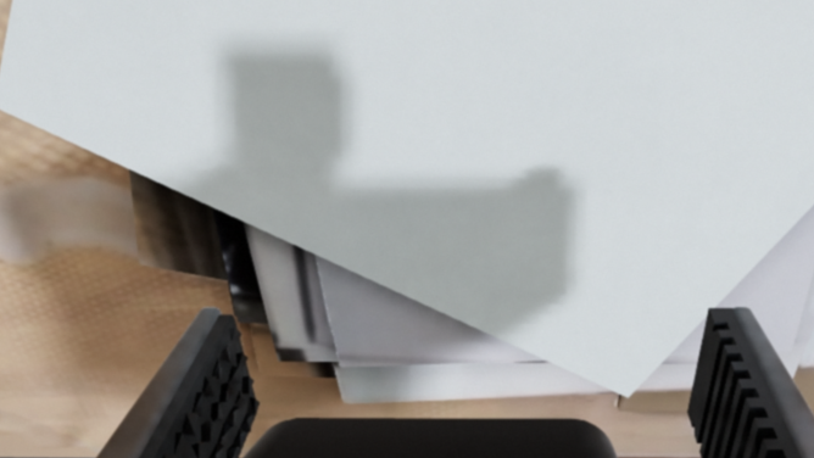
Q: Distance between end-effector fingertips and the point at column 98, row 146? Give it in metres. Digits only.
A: 0.143
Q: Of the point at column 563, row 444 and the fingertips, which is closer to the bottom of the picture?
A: the point at column 563, row 444
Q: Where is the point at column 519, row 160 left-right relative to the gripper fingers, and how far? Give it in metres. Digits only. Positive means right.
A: +0.010
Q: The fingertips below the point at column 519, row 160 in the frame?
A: yes
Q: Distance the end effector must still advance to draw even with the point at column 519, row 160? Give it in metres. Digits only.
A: 0.092
